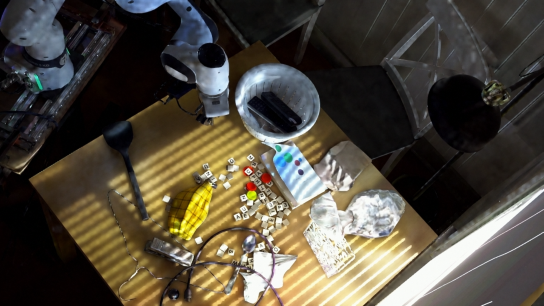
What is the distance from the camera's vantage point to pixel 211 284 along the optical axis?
184.1 cm

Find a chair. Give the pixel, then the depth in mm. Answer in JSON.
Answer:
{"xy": [339, 91], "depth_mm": 2517}

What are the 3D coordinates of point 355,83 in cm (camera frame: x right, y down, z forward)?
(33.2, -27.8, 255.1)

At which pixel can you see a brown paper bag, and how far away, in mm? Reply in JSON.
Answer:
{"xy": [343, 158], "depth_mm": 2099}

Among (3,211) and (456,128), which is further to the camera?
(3,211)

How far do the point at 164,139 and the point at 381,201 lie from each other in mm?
709

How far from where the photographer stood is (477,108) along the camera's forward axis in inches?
62.14

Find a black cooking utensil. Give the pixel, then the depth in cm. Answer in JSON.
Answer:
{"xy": [114, 138], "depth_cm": 194.7}

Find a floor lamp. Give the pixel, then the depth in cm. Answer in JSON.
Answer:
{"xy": [454, 109], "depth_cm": 158.4}

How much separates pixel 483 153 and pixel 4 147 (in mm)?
1889

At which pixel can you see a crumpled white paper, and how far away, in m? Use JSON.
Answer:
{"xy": [252, 293], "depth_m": 1.836}

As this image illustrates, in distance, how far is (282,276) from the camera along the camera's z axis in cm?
189.0

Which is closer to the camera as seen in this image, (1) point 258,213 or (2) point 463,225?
(1) point 258,213

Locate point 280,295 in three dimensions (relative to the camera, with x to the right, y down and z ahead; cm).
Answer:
(2.4, 41.5, 187.0)

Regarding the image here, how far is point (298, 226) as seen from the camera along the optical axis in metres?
1.974

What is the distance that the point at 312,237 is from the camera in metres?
1.965

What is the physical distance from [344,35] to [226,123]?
114.5cm

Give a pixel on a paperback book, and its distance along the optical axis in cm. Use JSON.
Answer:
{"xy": [295, 188], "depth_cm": 198.7}

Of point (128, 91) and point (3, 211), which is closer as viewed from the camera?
point (3, 211)

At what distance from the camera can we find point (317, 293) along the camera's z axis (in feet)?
6.221

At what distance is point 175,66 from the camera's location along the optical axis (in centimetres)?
161.4

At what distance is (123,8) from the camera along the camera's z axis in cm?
148.4

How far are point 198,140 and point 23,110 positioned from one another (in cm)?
53.1
